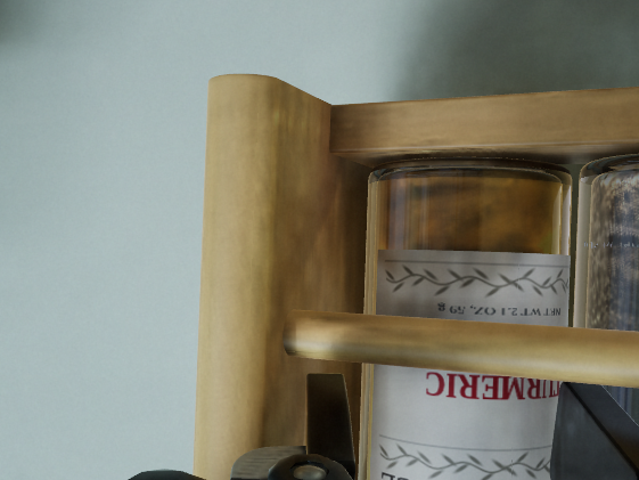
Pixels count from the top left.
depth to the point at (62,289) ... 0.301 m
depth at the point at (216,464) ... 0.158 m
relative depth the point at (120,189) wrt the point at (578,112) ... 0.126 m
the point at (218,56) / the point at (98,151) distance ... 0.057 m
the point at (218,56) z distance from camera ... 0.277 m
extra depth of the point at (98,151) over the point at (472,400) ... 0.124 m
